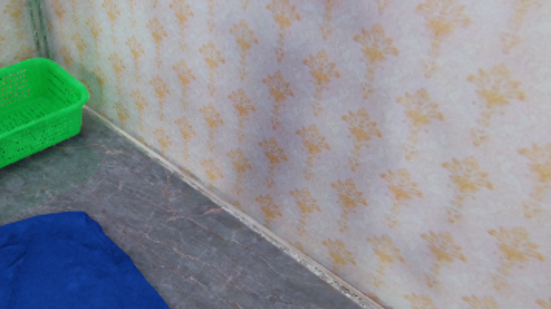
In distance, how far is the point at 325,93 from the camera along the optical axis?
31.44 inches

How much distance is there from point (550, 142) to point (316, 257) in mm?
447

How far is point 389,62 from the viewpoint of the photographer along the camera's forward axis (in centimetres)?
70.9

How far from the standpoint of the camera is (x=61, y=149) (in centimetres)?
114.2

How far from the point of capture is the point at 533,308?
0.754 metres

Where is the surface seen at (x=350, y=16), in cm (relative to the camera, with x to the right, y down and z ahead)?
(9.0, -17.4, 71.1)

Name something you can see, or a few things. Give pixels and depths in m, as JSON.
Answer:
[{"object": "green basket", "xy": [51, 93], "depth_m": 1.251}]

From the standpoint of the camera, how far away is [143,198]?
1.047 meters

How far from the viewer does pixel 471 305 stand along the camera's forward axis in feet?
2.672

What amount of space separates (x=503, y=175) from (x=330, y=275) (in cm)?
35.9

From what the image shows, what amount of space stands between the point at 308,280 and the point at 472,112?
0.399 metres

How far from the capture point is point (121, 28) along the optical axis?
1.057 metres

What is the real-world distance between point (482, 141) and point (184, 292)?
0.488 metres

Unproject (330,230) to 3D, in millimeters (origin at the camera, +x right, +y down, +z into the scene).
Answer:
(80, 118, 930)

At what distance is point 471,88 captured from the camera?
0.660 m
